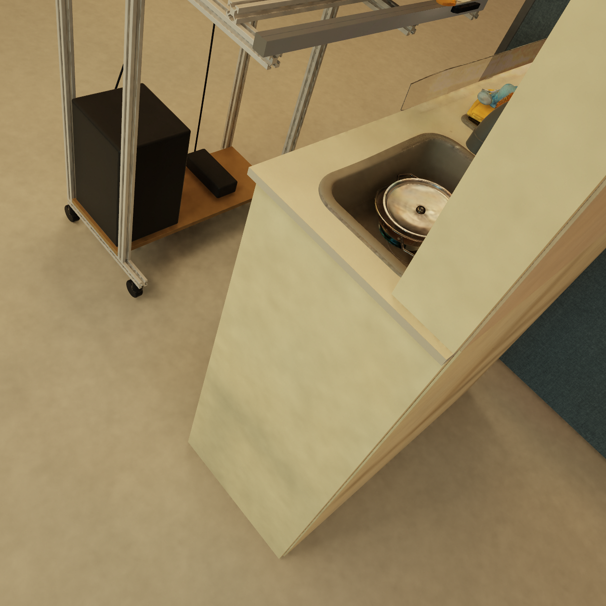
Input: Identify the one closer to the camera: the point at column 13, row 466 or the point at column 78, row 305. Reply in plain English.
Output: Between the point at column 13, row 466 and the point at column 78, row 305, the one closer to the camera is the point at column 13, row 466.
Input: Give me the depth of the point at column 406, row 72. (Unit: millimeters) Reply in plain English.
Output: The depth at the point at column 406, row 72 is 2268 mm.
Input: What's the range from the camera to the point at column 462, row 552? (Unit: millimeters) Reply in plain English.
Output: In camera coordinates, the point at column 462, row 552 has a depth of 1133 mm.
